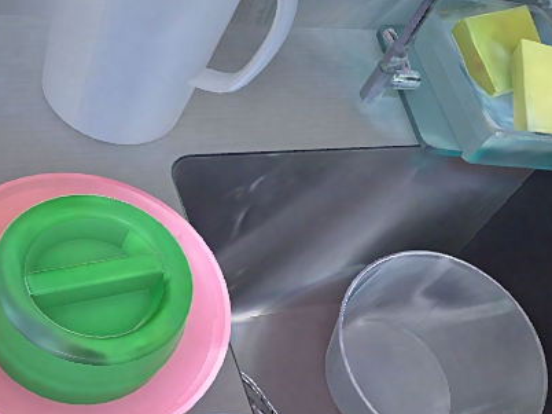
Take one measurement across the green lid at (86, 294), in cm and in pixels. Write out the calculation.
Real size ≈ 13.2 cm
Opposite edges: (37, 394), (132, 205)
Size in the image = sqrt((132 - 37)^2 + (394 - 205)^2) = 212 px
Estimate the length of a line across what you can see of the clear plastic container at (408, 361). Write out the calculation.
Real size ≈ 23.9 cm
Opposite edges: (332, 335), (547, 374)
Size in the image = sqrt((547 - 332)^2 + (374 - 335)^2) = 219 px
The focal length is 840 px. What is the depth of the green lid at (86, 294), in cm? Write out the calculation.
Depth = focal length * real size / size in the image = 840 * 13.2 / 212 = 52.3 cm
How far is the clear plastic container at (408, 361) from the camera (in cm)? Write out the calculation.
Depth = focal length * real size / size in the image = 840 * 23.9 / 219 = 91.7 cm
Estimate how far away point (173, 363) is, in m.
0.56
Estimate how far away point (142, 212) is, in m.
0.56
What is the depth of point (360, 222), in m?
0.89
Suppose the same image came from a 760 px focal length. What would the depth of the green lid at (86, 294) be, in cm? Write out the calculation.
Depth = focal length * real size / size in the image = 760 * 13.2 / 212 = 47.3 cm
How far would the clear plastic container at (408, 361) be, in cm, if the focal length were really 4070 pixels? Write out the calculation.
Depth = focal length * real size / size in the image = 4070 * 23.9 / 219 = 444.2 cm
